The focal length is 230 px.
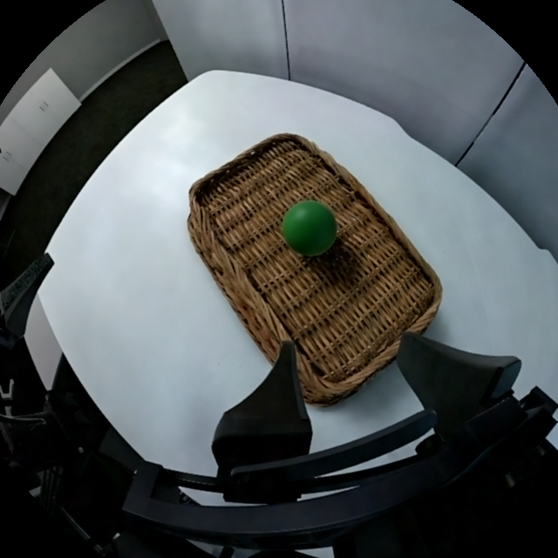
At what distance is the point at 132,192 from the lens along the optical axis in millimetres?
315

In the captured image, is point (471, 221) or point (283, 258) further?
point (471, 221)

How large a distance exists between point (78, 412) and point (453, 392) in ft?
1.433

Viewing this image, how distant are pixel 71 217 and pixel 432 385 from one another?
1.995ft

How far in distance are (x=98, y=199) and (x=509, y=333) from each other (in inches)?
29.66

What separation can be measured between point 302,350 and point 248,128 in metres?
0.349

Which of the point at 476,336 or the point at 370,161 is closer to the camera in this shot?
the point at 476,336

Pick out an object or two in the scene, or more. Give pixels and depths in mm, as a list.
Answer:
- green ball [306, 230]: 155 mm
- brown wicker basket [273, 258]: 201 mm

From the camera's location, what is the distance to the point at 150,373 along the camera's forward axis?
24.6 cm

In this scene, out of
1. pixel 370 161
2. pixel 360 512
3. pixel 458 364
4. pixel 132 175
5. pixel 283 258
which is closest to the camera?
pixel 360 512

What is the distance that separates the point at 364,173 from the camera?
279mm

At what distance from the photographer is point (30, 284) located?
10.2 centimetres

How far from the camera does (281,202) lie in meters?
0.213

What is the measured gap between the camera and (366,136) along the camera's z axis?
0.296 metres

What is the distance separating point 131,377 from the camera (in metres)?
0.246

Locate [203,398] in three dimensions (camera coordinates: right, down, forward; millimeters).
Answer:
(-90, 142, 235)

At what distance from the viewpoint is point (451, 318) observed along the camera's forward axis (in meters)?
0.226

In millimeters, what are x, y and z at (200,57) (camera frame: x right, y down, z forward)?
(-215, -612, 382)
